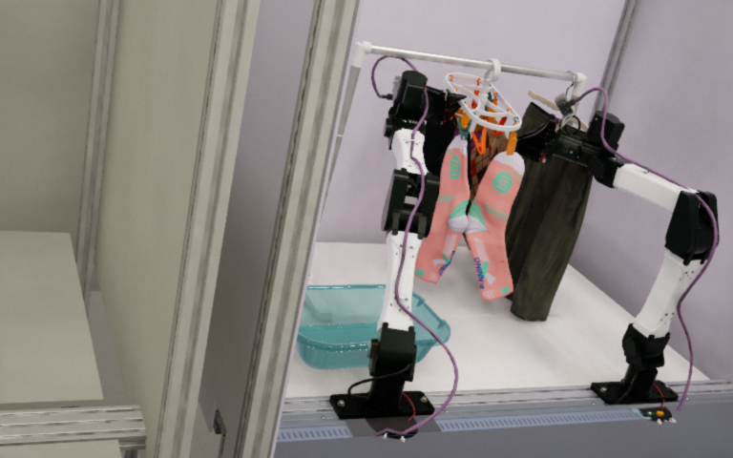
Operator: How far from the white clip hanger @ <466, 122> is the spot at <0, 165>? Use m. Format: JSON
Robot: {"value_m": 1.07}
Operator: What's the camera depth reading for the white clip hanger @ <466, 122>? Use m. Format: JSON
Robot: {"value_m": 2.11}
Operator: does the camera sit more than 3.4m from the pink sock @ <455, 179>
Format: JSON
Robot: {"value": false}
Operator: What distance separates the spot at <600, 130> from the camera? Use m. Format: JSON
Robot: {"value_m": 2.03}
